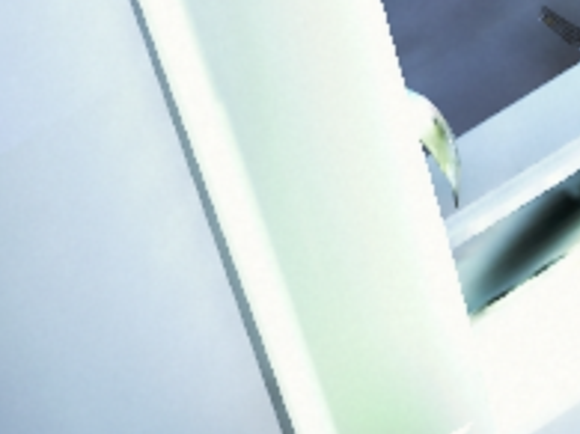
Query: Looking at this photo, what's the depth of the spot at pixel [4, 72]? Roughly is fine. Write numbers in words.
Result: One hundred seventeen centimetres.
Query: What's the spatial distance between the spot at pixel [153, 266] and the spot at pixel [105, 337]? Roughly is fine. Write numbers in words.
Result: Five centimetres.
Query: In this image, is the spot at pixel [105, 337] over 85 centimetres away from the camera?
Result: Yes.
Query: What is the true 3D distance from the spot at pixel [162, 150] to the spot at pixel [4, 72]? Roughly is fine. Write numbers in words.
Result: Eleven centimetres.
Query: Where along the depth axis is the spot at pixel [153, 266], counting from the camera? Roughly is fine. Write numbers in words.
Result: One hundred twenty-nine centimetres.
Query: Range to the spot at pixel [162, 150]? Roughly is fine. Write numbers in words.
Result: One hundred twenty-five centimetres.
